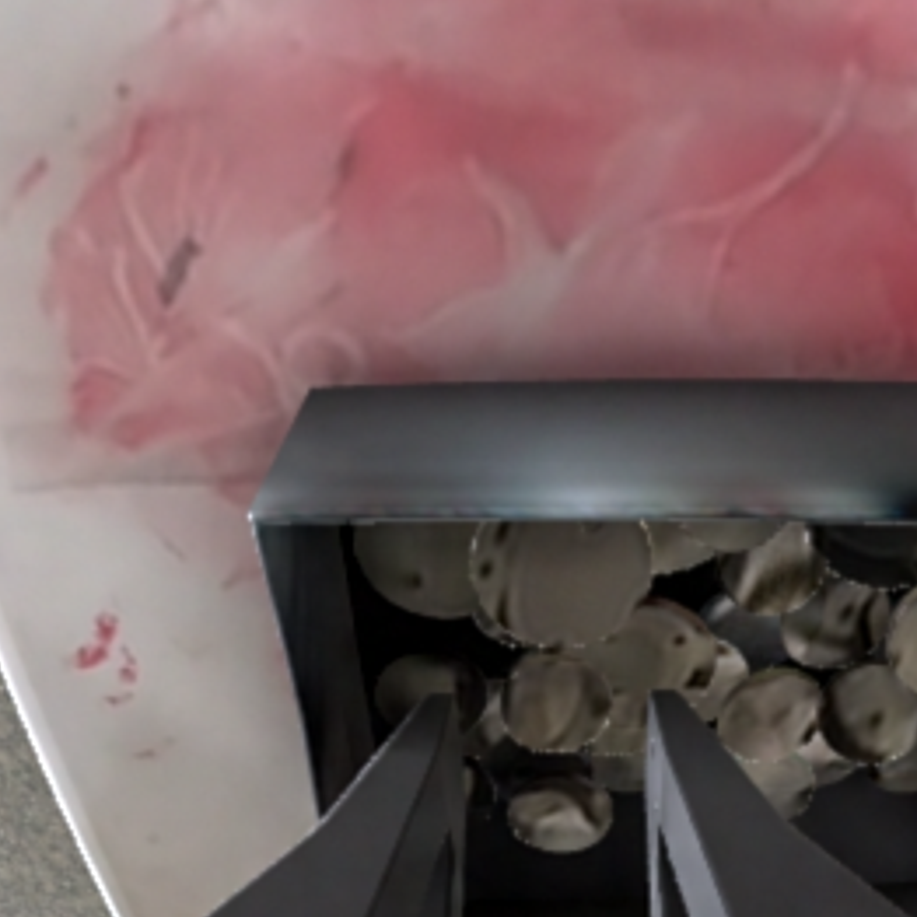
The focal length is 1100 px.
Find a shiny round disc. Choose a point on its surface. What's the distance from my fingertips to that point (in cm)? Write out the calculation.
Where the fingertips would meet: pixel (554, 733), depth ~ 12.0 cm
Shiny round disc: pixel (568, 705), depth ~ 12.5 cm
Forward = object depth - fingertip depth = 12.5 - 12.0 = 0.5 cm
Right of the fingertips ~ 0.2 cm
Down from the fingertips ~ -0.3 cm
Distance = sqrt(forward**2 + right**2 + down**2) = sqrt(0.5**2 + 0.2**2 + (-0.3)**2) = 0.6 cm
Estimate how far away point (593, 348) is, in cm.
10.9
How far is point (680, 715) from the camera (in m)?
0.106
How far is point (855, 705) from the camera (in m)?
0.126
